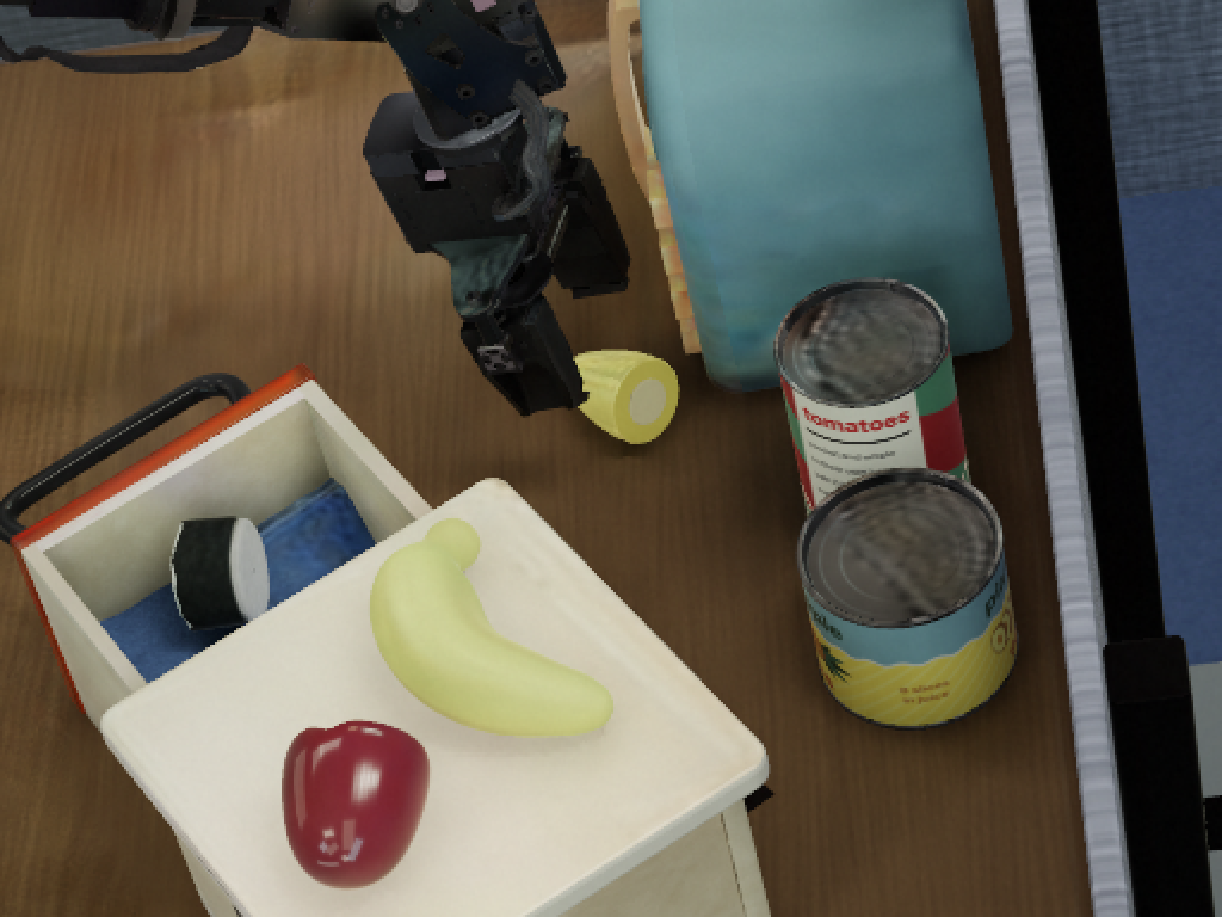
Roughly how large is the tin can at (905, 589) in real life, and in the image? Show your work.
Actual span ≈ 8.4 cm
Endpoints: (887, 468), (927, 728)
Span in pixels = sqrt((927 - 887)^2 + (728 - 468)^2) = 263 px
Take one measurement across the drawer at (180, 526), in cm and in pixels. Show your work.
Actual span ≈ 11.9 cm
Endpoints: (40, 619), (346, 418)
Span in pixels = sqrt((346 - 40)^2 + (619 - 418)^2) = 366 px
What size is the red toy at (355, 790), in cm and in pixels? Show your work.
Actual span ≈ 4.9 cm
Endpoints: (355, 719), (355, 890)
Span in pixels = 890 - 719 = 171 px
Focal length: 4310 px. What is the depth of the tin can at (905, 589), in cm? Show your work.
Distance from the camera = focal length * actual span / span in pixels = 4310 * 8.4 / 263 = 137.7 cm
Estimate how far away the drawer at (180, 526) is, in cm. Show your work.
Distance from the camera = focal length * actual span / span in pixels = 4310 * 11.9 / 366 = 140.1 cm
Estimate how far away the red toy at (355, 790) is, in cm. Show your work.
Distance from the camera = focal length * actual span / span in pixels = 4310 * 4.9 / 171 = 123.5 cm
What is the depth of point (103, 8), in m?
1.316
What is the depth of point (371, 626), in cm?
131.5
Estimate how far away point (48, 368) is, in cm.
155.8
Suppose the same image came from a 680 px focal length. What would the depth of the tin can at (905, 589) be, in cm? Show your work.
Distance from the camera = focal length * actual span / span in pixels = 680 * 8.4 / 263 = 21.7 cm
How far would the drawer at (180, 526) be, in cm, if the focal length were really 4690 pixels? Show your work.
Distance from the camera = focal length * actual span / span in pixels = 4690 * 11.9 / 366 = 152.5 cm
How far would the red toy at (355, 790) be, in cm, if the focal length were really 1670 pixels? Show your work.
Distance from the camera = focal length * actual span / span in pixels = 1670 * 4.9 / 171 = 47.9 cm
